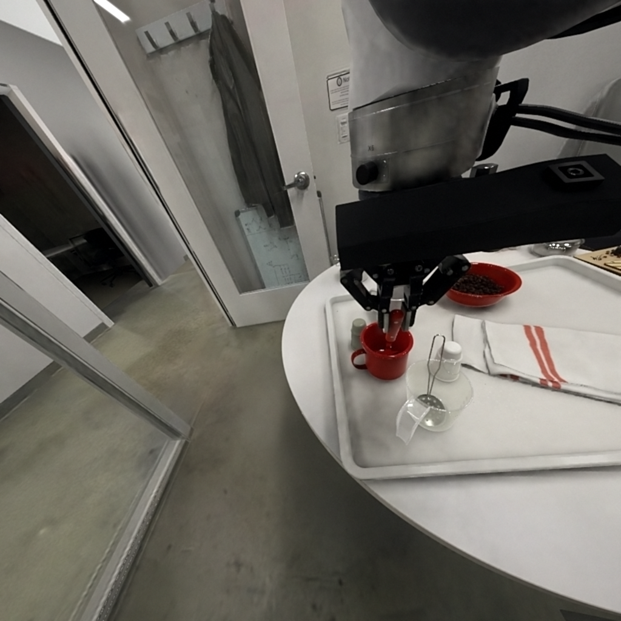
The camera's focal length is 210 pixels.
Question: In three-dimensional space, how far apart are the white towel at pixel [593, 373] and the red utensil at pixel [397, 313] in inches?
Answer: 14.0

Question: How far would I have to move to get from the red bowl at pixel [505, 279] to the metal slotted spoon at pixel [439, 402] in a straight line in inches?
Answer: 15.2

Question: Estimate depth: the red utensil at pixel [397, 313]. In inches, please.
Answer: 9.9

Question: Say how far pixel [518, 575] is from pixel [520, 53]. In inches, please.
Answer: 72.9

Question: i need the depth for pixel [520, 53]
In inches, please.
Answer: 38.7

Question: Determine whether the white towel at pixel [593, 373] is located at a distance greater than 6 inches from the camera. Answer yes or no.
Answer: Yes.

